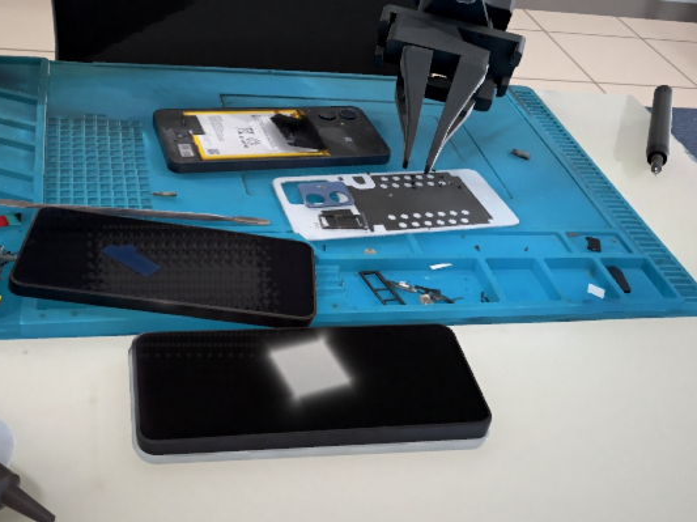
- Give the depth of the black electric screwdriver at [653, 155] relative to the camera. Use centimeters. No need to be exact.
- The camera sees the black electric screwdriver at [653, 155] at a depth of 67 centimeters.
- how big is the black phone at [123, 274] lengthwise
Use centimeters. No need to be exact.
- The estimate for the length of the black phone at [123, 274] is 16 centimeters.
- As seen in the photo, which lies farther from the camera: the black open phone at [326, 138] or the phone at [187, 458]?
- Between the black open phone at [326, 138] and the phone at [187, 458], the one lying at greater depth is the black open phone.
